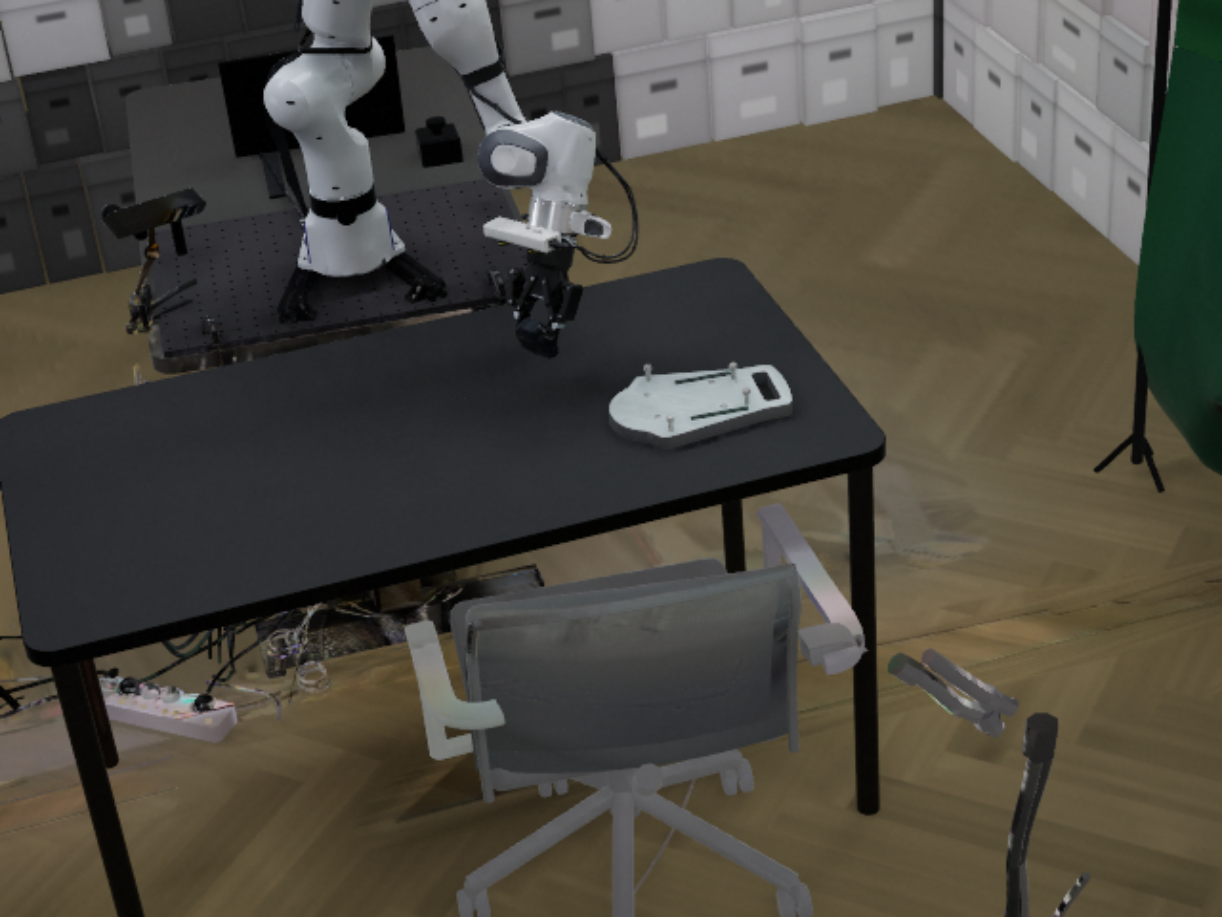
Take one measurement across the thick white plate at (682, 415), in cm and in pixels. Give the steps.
Real span ≈ 28.2 cm
Edges: (609, 408), (792, 403)
Apparent span = √((792 − 609)² + (408 − 403)²) = 183 px
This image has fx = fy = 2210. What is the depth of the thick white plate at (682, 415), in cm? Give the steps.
Depth = focal length × real span ÷ apparent span = 2210 × 28.2 ÷ 183 = 340.6 cm
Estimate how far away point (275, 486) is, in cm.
334.1
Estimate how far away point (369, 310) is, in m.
3.776
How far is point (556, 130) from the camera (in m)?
3.387
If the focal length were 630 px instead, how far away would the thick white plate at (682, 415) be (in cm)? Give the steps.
Depth = focal length × real span ÷ apparent span = 630 × 28.2 ÷ 183 = 97.1 cm
